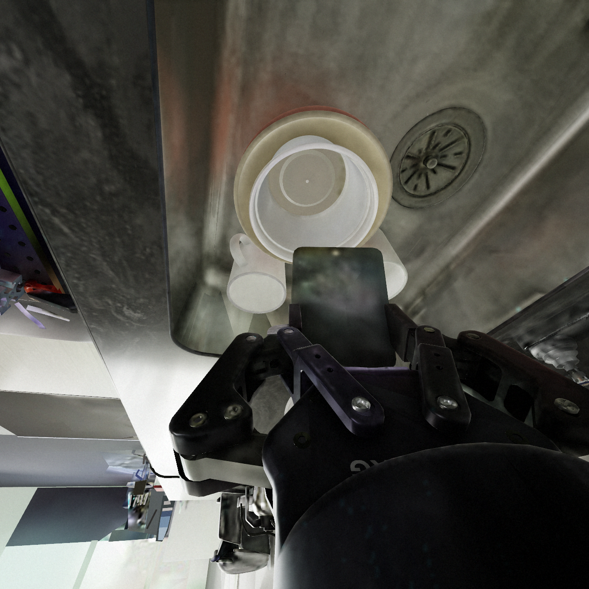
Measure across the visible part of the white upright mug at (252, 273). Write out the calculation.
Real size ~ 7.1 cm
Edges: (231, 272), (285, 275)
Apparent size = sqrt((285 - 231)**2 + (275 - 272)**2) = 54 px
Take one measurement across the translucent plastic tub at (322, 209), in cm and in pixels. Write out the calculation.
Real size ~ 11.1 cm
Edges: (248, 210), (375, 180)
Apparent size = sqrt((375 - 248)**2 + (210 - 180)**2) = 130 px
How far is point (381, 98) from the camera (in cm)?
25.0
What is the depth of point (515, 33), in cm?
22.0
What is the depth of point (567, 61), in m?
0.234
